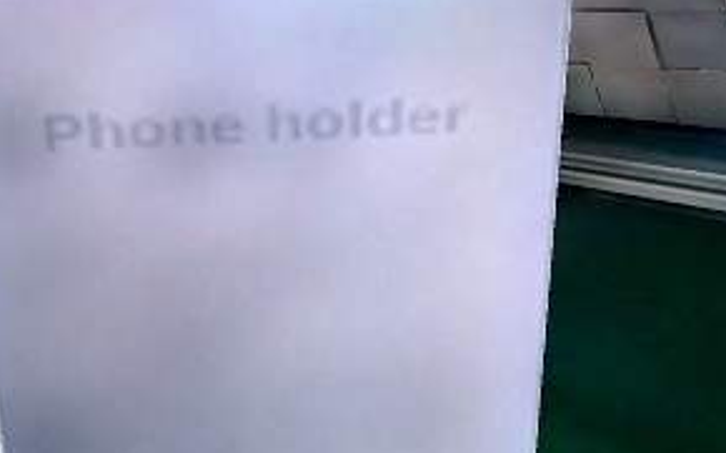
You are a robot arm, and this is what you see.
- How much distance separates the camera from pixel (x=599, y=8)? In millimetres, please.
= 831
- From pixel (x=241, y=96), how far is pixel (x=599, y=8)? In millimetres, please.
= 777
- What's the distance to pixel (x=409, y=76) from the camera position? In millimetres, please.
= 82
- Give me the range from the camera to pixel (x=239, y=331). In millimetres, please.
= 88
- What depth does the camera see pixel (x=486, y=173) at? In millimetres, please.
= 85
